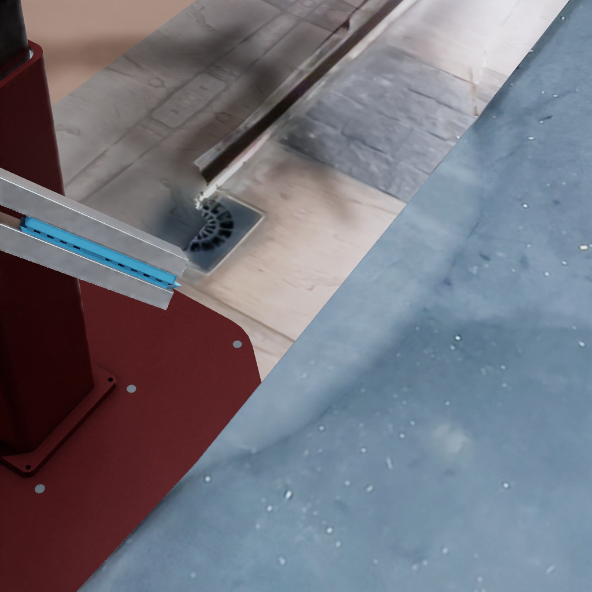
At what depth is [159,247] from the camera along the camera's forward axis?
0.307 m

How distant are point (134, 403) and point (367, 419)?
0.842 m

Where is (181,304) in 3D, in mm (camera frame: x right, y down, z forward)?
(-159, 12, 1449)

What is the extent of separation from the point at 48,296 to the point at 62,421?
9.01 inches

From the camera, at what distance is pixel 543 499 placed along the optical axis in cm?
51.4

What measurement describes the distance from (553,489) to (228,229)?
1.499 m

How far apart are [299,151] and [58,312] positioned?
104.4 centimetres

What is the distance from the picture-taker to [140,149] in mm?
2105

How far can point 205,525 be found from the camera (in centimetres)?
49.4

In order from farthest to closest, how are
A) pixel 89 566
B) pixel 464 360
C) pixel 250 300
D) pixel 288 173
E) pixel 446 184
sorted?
1. pixel 288 173
2. pixel 250 300
3. pixel 89 566
4. pixel 446 184
5. pixel 464 360

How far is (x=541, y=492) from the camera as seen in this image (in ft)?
1.693

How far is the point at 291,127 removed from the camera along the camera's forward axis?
2.174m

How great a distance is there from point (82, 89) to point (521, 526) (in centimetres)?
188.3

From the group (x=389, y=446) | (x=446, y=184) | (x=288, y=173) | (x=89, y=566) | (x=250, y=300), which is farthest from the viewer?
(x=288, y=173)

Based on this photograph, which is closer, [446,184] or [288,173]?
[446,184]

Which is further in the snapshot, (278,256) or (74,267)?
(278,256)

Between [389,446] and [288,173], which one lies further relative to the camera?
[288,173]

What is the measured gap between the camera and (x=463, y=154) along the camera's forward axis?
2.205ft

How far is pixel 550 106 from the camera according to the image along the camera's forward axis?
70.8 centimetres

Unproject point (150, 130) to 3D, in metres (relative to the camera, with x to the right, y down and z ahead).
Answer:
(-0.301, -0.340, 2.142)

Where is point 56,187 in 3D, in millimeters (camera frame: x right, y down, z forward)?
(-243, -110, 1053)

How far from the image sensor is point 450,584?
482mm

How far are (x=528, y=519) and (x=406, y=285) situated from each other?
15.5 centimetres
